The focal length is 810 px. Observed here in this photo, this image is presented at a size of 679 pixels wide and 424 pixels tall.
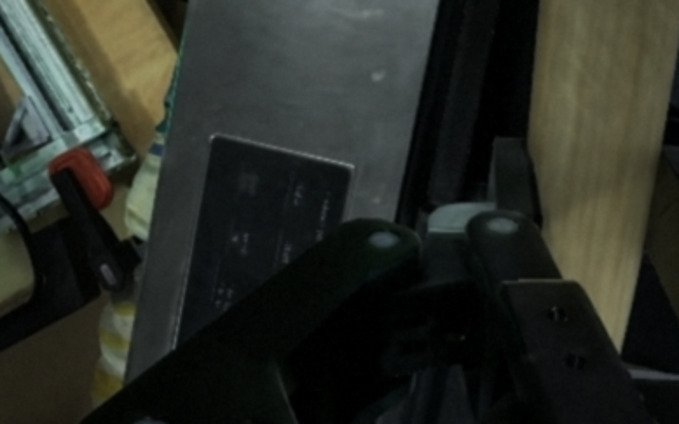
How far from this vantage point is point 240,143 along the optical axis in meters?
0.428

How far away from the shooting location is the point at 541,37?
14.9 centimetres

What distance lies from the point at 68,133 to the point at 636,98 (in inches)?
19.92

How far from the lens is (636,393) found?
8.1cm

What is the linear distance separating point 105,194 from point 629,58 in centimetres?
48.7

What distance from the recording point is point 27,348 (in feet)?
4.691

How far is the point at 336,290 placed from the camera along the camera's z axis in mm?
108

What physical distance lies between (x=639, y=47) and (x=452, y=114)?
0.742 feet

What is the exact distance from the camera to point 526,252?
0.115 m

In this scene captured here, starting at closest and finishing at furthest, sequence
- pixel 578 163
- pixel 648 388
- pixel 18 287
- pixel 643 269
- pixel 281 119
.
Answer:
pixel 648 388 < pixel 578 163 < pixel 643 269 < pixel 281 119 < pixel 18 287

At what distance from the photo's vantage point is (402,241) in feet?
0.389

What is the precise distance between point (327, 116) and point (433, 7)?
0.249 feet

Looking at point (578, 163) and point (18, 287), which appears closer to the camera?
point (578, 163)

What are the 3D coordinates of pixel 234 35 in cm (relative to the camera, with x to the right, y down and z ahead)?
(-5.4, -9.2, 42.3)

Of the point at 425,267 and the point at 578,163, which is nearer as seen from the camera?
the point at 425,267

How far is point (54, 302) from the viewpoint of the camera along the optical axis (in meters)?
0.601

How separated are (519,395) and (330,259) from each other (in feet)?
0.118

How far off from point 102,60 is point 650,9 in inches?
20.70

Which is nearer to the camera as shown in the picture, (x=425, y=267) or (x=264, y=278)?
(x=425, y=267)

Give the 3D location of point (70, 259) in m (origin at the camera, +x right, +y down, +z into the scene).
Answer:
(-0.189, 0.033, 0.597)

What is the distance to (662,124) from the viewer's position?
0.500 ft

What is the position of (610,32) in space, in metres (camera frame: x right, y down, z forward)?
(0.051, -0.034, 0.147)

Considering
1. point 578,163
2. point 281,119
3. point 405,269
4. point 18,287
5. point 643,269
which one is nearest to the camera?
point 405,269
